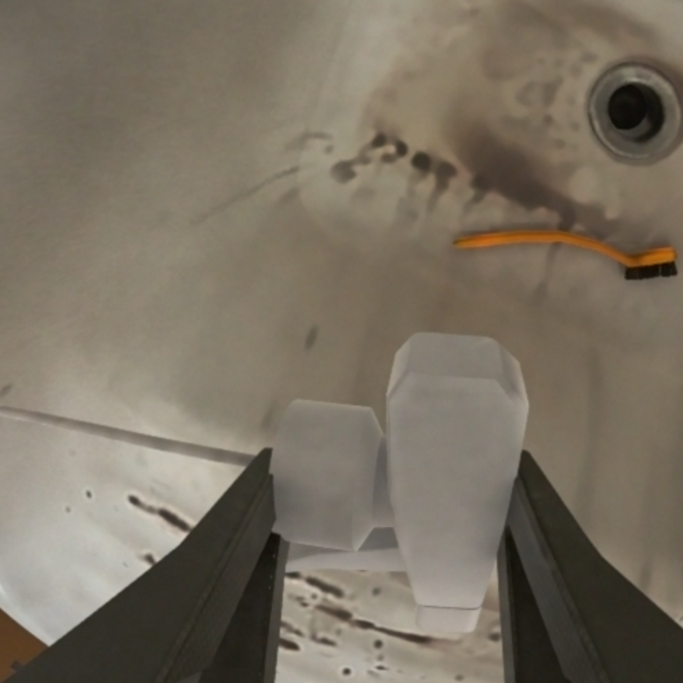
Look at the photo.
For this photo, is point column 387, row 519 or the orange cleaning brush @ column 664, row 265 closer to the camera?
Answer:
point column 387, row 519
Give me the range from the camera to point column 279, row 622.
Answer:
around 3.6 in
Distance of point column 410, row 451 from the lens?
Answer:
around 3.3 in
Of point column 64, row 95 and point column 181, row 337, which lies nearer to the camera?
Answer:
point column 64, row 95
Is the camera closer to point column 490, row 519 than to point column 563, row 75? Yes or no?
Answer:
yes
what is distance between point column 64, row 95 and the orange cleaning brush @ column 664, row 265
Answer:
around 13.1 in
